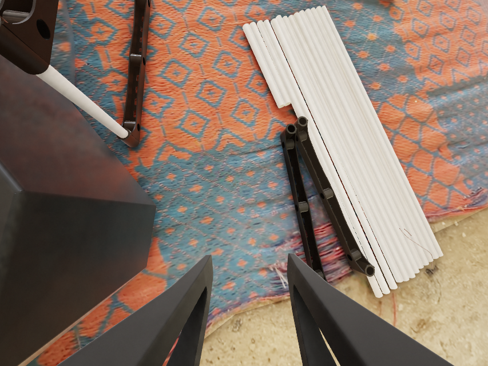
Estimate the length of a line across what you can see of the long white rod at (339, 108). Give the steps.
Actual size ≈ 57.4 cm
Opposite edges: (295, 13), (417, 273)
Apparent size = √((417 - 295)² + (273 - 13)²) = 287 px
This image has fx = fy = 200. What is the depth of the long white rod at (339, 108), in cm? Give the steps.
Distance = focal length · actual size / apparent size = 200 · 57.4 / 287 = 40.0 cm
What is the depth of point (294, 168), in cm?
37.5
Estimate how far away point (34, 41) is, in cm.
14.2
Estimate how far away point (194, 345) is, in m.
0.076
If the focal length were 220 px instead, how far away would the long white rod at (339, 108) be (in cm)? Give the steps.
Distance = focal length · actual size / apparent size = 220 · 57.4 / 287 = 44.0 cm
